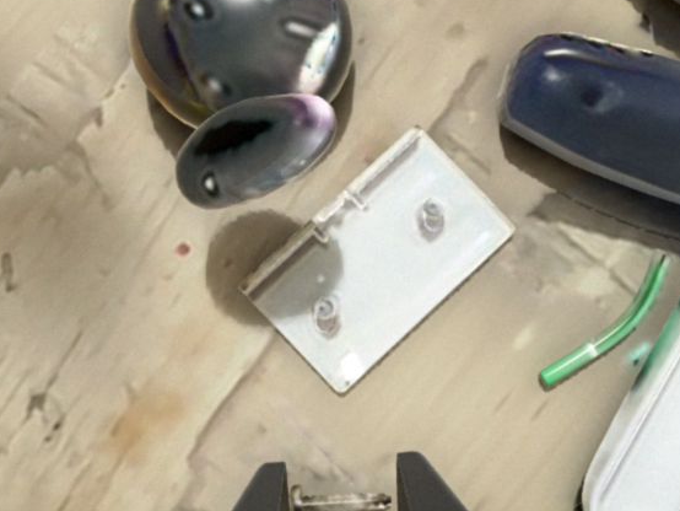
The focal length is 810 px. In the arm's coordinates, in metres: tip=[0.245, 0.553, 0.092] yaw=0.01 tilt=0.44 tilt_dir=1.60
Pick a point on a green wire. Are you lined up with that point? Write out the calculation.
Green wire: at (658, 269)
Where the gripper would land: (340, 416)
Gap right in the image ≈ 0.058 m
Gap up in the image ≈ 0.022 m
Image right, in the arm's axes = (cos(yaw), sin(yaw)) = (cos(0.01), sin(0.01)) = (1.000, 0.010)
Image up, in the arm's axes = (-sin(yaw), cos(yaw)) = (-0.010, 1.000)
Move = gap right * image right + gap up * image up = 0.058 * (1.000, 0.010) + 0.022 * (-0.010, 1.000) = (0.058, 0.023) m
Target = tip + move = (0.245, 0.553) + (0.058, 0.023) = (0.303, 0.576) m
Length of the move = sqrt(0.058^2 + 0.023^2) = 0.062 m
Lined up (within 0.02 m)? 0.062 >= 0.02, so no
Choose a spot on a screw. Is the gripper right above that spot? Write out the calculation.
Screw: at (314, 505)
Where the gripper would land: (340, 416)
Gap right in the image ≈ -0.005 m
Gap up in the image ≈ -0.014 m
Image right, in the arm's axes = (cos(yaw), sin(yaw)) = (cos(0.01), sin(0.01)) = (1.000, 0.010)
Image up, in the arm's axes = (-sin(yaw), cos(yaw)) = (-0.010, 1.000)
Move = gap right * image right + gap up * image up = -0.005 * (1.000, 0.010) + (-0.014) * (-0.010, 1.000) = (-0.005, -0.014) m
Target = tip + move = (0.245, 0.553) + (-0.005, -0.014) = (0.240, 0.539) m
Length of the move = sqrt((-0.005)^2 + (-0.014)^2) = 0.015 m
Lined up (within 0.02 m)? 0.015 < 0.02, so yes
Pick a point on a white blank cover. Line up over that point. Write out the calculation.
White blank cover: at (347, 304)
Where the gripper would land: (340, 416)
Gap right in the image ≈ 0.002 m
Gap up in the image ≈ 0.020 m
Image right, in the arm's axes = (cos(yaw), sin(yaw)) = (cos(0.01), sin(0.01)) = (1.000, 0.010)
Image up, in the arm's axes = (-sin(yaw), cos(yaw)) = (-0.010, 1.000)
Move = gap right * image right + gap up * image up = 0.002 * (1.000, 0.010) + 0.020 * (-0.010, 1.000) = (0.002, 0.020) m
Target = tip + move = (0.245, 0.553) + (0.002, 0.020) = (0.247, 0.573) m
Length of the move = sqrt(0.002^2 + 0.020^2) = 0.02010 m
Lined up already (within 0.02 m)? 0.02010 >= 0.02, so no
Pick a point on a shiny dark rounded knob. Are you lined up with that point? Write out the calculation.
Shiny dark rounded knob: at (208, 5)
Where the gripper would land: (340, 416)
Gap right in the image ≈ -0.017 m
Gap up in the image ≈ 0.068 m
Image right, in the arm's axes = (cos(yaw), sin(yaw)) = (cos(0.01), sin(0.01)) = (1.000, 0.010)
Image up, in the arm's axes = (-sin(yaw), cos(yaw)) = (-0.010, 1.000)
Move = gap right * image right + gap up * image up = -0.017 * (1.000, 0.010) + 0.068 * (-0.010, 1.000) = (-0.018, 0.068) m
Target = tip + move = (0.245, 0.553) + (-0.018, 0.068) = (0.227, 0.621) m
Length of the move = sqrt((-0.018)^2 + 0.068^2) = 0.070 m
Lined up (within 0.02 m)? 0.070 >= 0.02, so no
